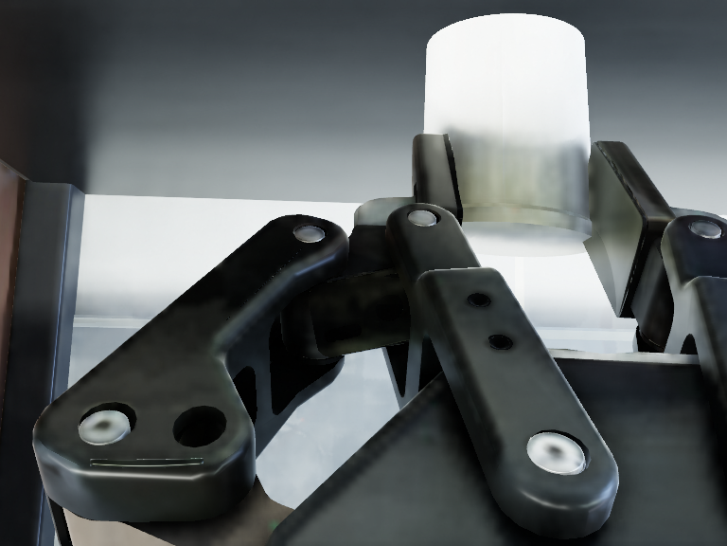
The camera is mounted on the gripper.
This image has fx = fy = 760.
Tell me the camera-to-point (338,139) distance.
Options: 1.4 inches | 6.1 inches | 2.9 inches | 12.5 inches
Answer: 12.5 inches
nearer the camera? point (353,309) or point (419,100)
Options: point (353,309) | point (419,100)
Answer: point (353,309)
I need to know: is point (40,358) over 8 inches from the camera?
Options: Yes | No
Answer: Yes
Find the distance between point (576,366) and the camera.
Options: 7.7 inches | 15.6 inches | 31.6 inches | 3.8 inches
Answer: 3.8 inches
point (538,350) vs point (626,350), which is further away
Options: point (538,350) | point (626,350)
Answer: point (626,350)
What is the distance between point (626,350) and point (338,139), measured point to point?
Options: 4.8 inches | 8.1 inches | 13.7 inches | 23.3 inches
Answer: 8.1 inches
